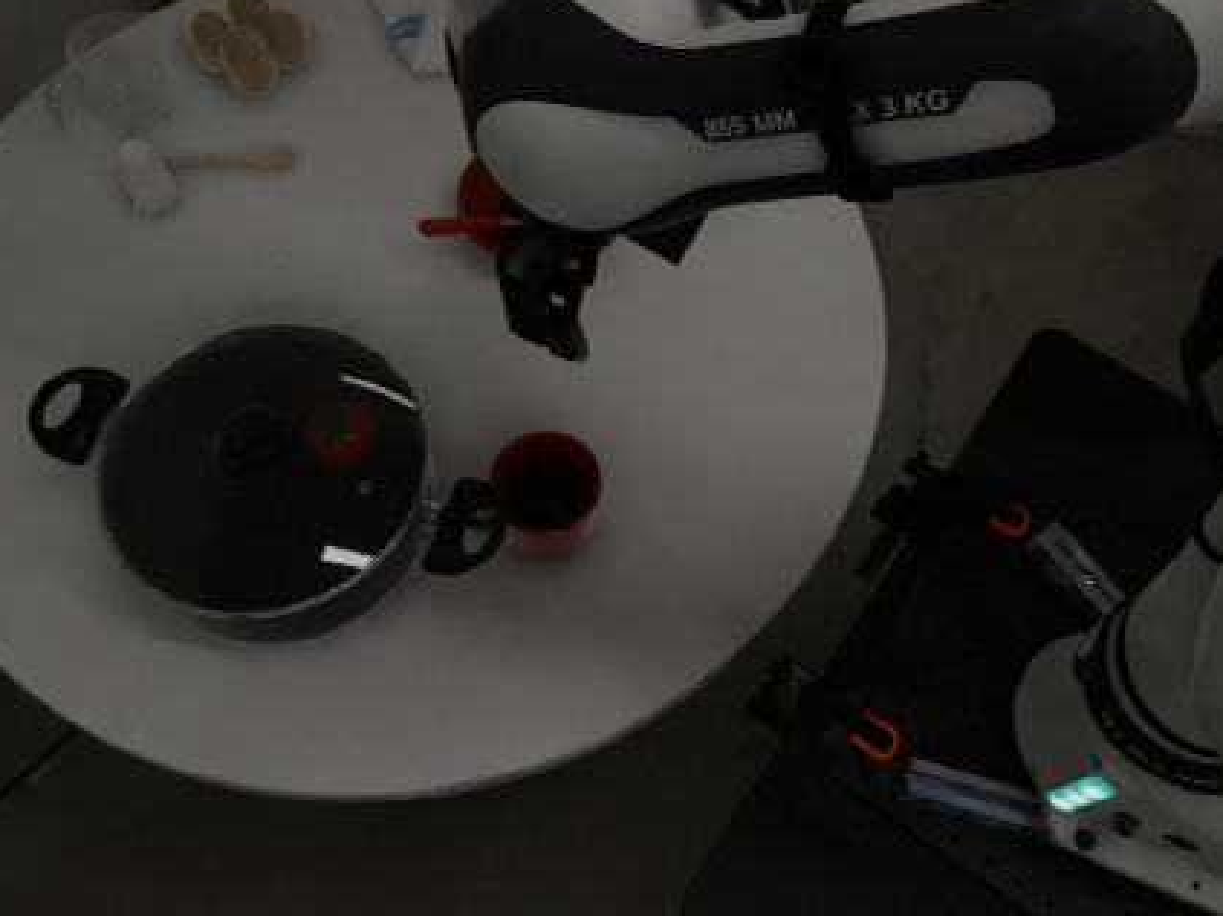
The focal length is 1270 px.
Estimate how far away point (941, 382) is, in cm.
207.7
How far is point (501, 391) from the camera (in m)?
1.151
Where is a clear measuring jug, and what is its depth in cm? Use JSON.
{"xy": [131, 85], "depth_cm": 120.8}
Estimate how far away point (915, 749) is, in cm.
92.9
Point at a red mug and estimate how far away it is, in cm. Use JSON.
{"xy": [501, 475], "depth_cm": 104.1}
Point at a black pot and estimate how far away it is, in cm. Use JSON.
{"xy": [472, 495], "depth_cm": 98.1}
